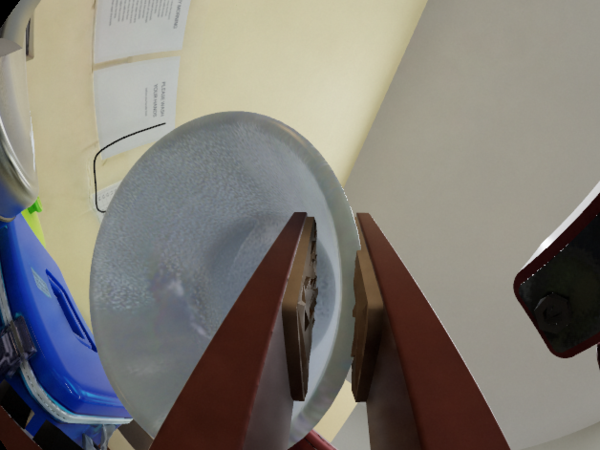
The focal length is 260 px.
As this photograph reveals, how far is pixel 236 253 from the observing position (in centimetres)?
11.9

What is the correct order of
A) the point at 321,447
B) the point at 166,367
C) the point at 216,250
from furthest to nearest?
the point at 321,447
the point at 216,250
the point at 166,367

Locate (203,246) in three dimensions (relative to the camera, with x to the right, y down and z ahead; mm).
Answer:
(-46, 10, 119)

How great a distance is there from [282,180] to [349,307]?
50mm

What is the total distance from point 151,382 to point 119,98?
86.8cm

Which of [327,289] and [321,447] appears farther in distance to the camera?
[321,447]

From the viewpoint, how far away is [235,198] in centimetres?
10.7

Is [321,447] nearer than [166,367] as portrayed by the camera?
No

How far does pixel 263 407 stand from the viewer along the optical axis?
0.067 feet

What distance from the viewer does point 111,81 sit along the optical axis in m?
0.56

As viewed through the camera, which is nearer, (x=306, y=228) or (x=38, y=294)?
(x=306, y=228)

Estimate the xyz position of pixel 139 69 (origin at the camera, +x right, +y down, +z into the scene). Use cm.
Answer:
(-50.2, -47.6, 60.5)

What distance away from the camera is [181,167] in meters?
0.09

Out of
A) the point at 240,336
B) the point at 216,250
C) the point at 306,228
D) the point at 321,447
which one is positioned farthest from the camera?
the point at 321,447

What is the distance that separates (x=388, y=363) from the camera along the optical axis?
0.084 feet

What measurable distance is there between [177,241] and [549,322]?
0.665 ft

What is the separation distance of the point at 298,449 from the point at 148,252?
43.6 cm

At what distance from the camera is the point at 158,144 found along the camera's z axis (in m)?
0.08

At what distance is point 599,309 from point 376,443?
0.494 ft

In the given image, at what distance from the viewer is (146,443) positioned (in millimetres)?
859

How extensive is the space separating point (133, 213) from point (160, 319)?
4.5cm

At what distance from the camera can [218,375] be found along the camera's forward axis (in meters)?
0.02

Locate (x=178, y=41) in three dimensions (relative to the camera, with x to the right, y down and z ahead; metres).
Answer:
(-0.402, -0.587, 0.641)
